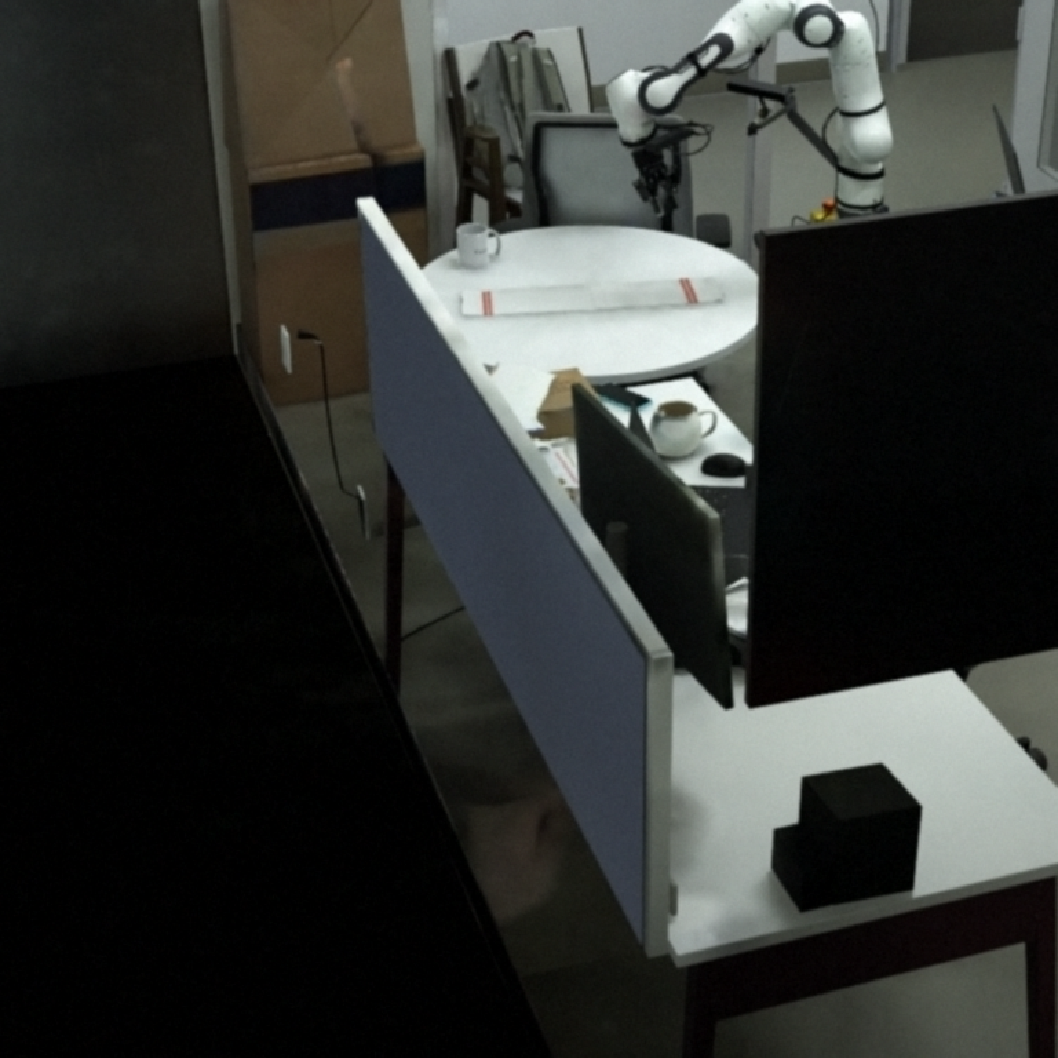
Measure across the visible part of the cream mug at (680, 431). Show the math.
True span ≈ 12.6 cm
Endpoints: (674, 455), (689, 402)
Apparent span = √((689 - 674)² + (455 - 402)²) = 55 px
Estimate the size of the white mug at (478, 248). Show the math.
True span ≈ 12.3 cm
Endpoints: (478, 223), (478, 268)
Apparent span = 268 - 223 = 45 px
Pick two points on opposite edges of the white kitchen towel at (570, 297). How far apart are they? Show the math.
True span ≈ 65.5 cm
Endpoints: (461, 304), (720, 289)
Apparent span = √((720 - 461)² + (304 - 289)²) = 259 px
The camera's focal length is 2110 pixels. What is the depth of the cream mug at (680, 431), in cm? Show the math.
Depth = focal length · true span / apparent span = 2110 · 12.6 / 55 = 483.4 cm
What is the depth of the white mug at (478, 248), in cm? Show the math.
Depth = focal length · true span / apparent span = 2110 · 12.3 / 45 = 576.7 cm
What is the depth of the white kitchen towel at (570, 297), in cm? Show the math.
Depth = focal length · true span / apparent span = 2110 · 65.5 / 259 = 533.6 cm
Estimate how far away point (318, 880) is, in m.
4.54
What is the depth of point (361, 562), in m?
5.66
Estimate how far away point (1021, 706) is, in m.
5.04
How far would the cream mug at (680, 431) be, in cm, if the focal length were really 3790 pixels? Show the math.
Depth = focal length · true span / apparent span = 3790 · 12.6 / 55 = 868.3 cm
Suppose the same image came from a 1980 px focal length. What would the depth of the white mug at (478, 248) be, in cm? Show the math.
Depth = focal length · true span / apparent span = 1980 · 12.3 / 45 = 541.2 cm
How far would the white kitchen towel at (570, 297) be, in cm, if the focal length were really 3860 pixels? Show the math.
Depth = focal length · true span / apparent span = 3860 · 65.5 / 259 = 976.2 cm
